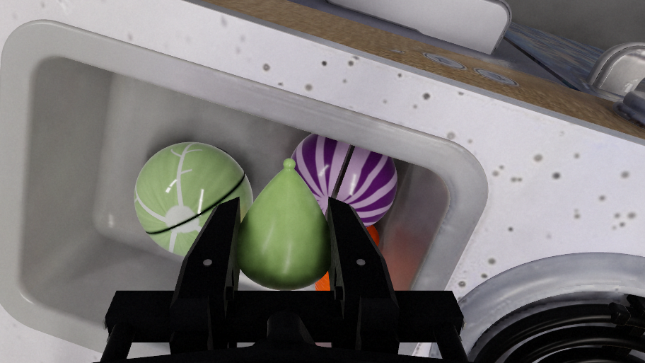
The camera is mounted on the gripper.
<question>the depth at the green pear-shaped toy in centimeters? Format: JSON</question>
<answer>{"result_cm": 15.3}</answer>
<question>Could you tell me the width of the green pear-shaped toy in centimeters? Format: JSON</question>
<answer>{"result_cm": 3.3}</answer>
